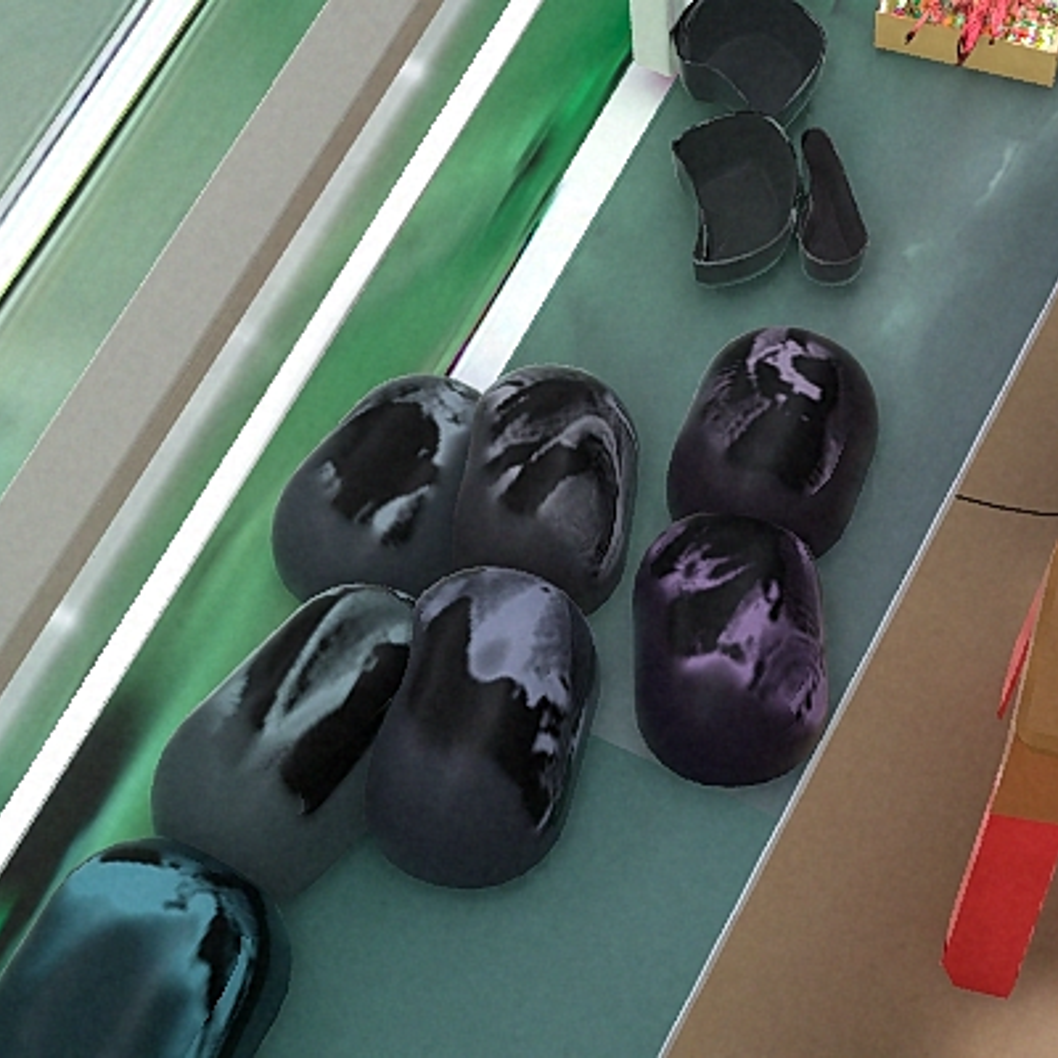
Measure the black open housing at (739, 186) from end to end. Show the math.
True span ≈ 14.9 cm
Edge pixels: (726, 113), (756, 274)
Apparent span = √((756 - 726)² + (274 - 113)²) = 164 px
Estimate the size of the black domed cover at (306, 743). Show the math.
True span ≈ 23.4 cm
Edge pixels: (201, 849), (412, 637)
Apparent span = √((412 - 201)² + (849 - 637)²) = 299 px
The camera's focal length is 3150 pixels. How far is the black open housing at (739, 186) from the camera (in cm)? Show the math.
Depth = focal length · true span / apparent span = 3150 · 14.9 / 164 = 286.2 cm
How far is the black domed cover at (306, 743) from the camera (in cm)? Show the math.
Depth = focal length · true span / apparent span = 3150 · 23.4 / 299 = 246.5 cm
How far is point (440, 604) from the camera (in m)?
2.51
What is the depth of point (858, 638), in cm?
260.4
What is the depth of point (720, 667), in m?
2.50
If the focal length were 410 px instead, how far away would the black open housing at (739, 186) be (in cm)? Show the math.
Depth = focal length · true span / apparent span = 410 · 14.9 / 164 = 37.2 cm
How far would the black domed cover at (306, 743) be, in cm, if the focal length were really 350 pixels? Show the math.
Depth = focal length · true span / apparent span = 350 · 23.4 / 299 = 27.4 cm
